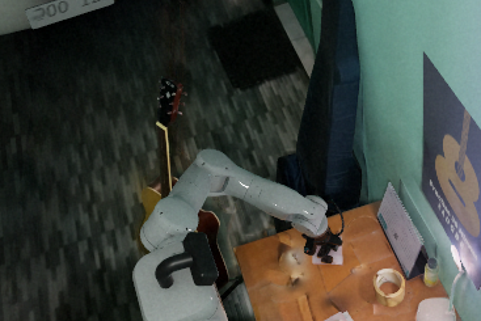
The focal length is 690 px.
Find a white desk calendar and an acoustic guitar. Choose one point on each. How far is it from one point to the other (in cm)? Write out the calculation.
White desk calendar: at (395, 214), depth ≈ 212.8 cm
Acoustic guitar: at (167, 88), depth ≈ 211.0 cm
Difference in the image plane ≈ 80.5 cm
Depth difference = 212.8 - 211.0 = 1.8 cm
Straight-line distance = √(difference in the image plane² + depth difference²) = √(80.5² + 1.8²) = 80.5 cm
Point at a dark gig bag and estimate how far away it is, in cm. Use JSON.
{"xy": [330, 164], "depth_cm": 243.3}
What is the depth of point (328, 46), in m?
2.180
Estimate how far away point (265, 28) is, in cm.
389.2
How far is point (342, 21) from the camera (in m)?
2.031
